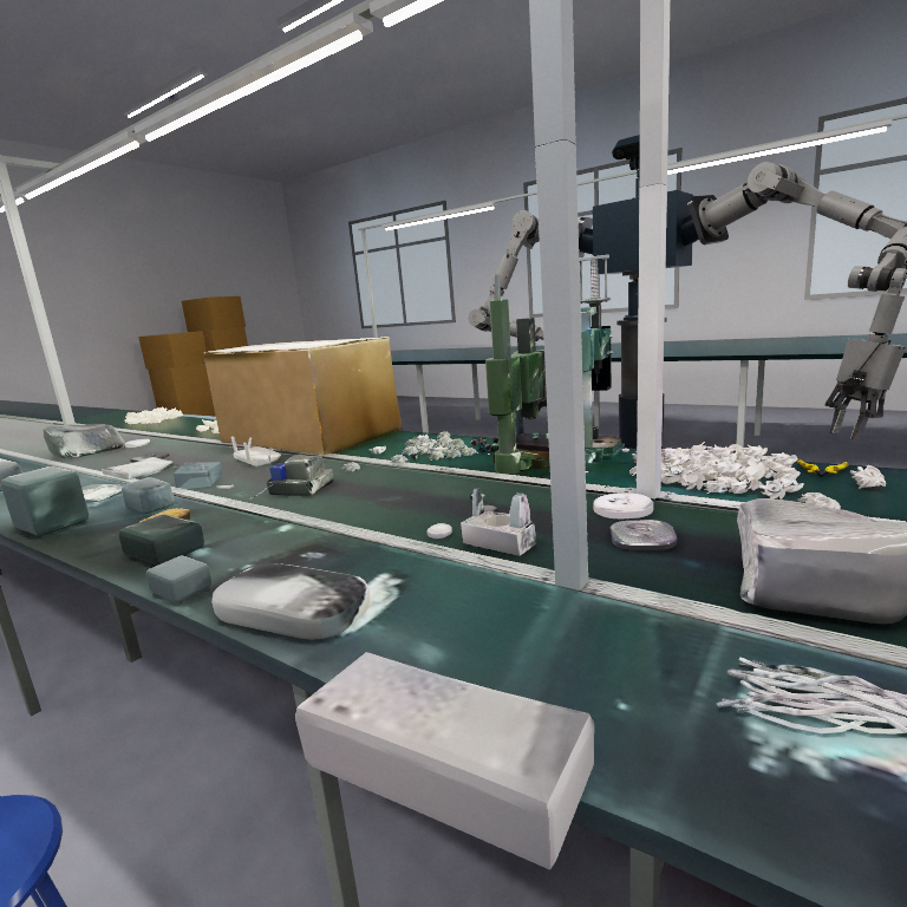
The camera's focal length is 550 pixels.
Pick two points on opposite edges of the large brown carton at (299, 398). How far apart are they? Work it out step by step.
True size ~ 68.8 cm
Opposite edges: (213, 406), (395, 391)
Size in pixels = sqrt((395 - 213)**2 + (406 - 391)**2) = 183 px
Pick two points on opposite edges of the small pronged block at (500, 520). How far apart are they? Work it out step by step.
True size ~ 12.5 cm
Opposite edges: (472, 514), (534, 528)
Size in pixels = sqrt((534 - 472)**2 + (528 - 514)**2) = 64 px
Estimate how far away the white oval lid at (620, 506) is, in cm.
106.4
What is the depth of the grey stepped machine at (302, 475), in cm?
141.9
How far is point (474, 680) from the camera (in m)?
0.658
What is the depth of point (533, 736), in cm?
46.9
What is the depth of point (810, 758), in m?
0.513
